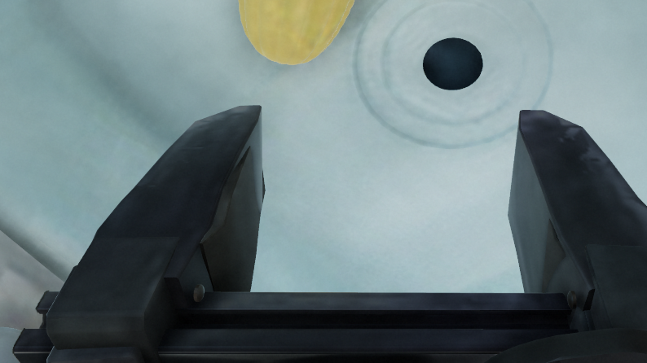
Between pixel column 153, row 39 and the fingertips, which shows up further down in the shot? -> The fingertips
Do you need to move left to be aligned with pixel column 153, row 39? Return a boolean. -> True
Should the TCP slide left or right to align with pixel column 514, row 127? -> right
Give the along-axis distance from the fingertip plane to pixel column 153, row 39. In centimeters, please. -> 6.7
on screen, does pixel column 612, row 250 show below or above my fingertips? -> Below
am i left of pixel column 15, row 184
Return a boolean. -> False
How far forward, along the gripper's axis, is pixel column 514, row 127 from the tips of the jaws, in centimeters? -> 5.7
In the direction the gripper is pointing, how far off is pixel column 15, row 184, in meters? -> 0.021
